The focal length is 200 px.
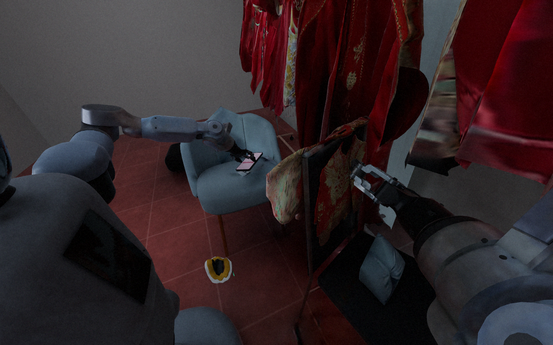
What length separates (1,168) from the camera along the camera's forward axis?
0.641ft

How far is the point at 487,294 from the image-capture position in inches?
5.40

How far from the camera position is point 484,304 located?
0.469 feet

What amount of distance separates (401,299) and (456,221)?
2.018ft

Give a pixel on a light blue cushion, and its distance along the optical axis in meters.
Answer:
[376, 276], 0.613 meters

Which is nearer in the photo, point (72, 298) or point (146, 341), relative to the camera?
point (72, 298)

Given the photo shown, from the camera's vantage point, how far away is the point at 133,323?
0.286m

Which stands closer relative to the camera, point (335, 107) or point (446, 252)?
point (446, 252)

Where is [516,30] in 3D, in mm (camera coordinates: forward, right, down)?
(304, 359, -212)

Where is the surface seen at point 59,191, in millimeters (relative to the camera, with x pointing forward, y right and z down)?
(261, -279, 24)

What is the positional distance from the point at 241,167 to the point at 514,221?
1.219 metres

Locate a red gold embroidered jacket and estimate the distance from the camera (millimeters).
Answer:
(329, 202), 585 millimeters

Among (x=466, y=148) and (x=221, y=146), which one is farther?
(x=221, y=146)

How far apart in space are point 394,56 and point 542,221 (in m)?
0.564

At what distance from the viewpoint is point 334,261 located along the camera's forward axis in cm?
75.1

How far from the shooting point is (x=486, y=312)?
14.7cm

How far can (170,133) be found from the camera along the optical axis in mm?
729

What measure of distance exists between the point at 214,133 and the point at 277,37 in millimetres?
648

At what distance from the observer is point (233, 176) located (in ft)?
3.855
